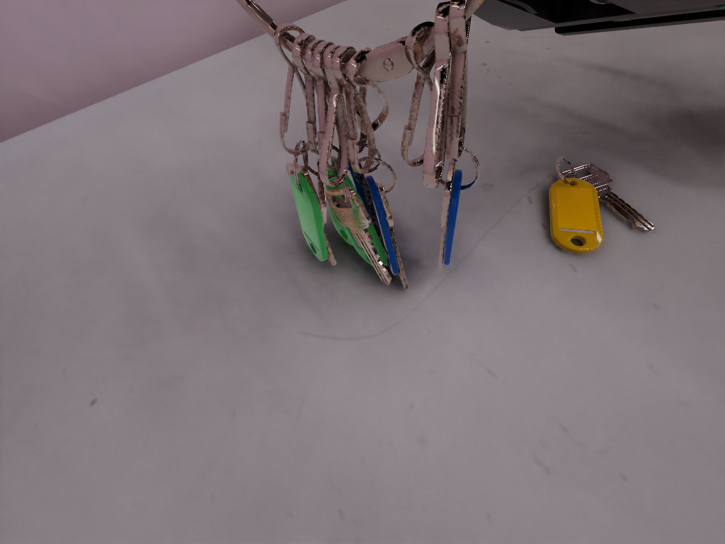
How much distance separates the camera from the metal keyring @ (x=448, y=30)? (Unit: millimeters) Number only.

59

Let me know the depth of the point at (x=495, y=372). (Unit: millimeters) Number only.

114

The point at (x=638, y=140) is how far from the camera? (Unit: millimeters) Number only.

177

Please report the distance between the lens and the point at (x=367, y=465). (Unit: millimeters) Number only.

102

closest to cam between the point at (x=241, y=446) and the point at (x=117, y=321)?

point at (x=241, y=446)

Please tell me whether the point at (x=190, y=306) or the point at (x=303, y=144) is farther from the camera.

point at (x=190, y=306)

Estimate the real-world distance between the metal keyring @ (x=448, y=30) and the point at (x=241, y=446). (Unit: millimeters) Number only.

140

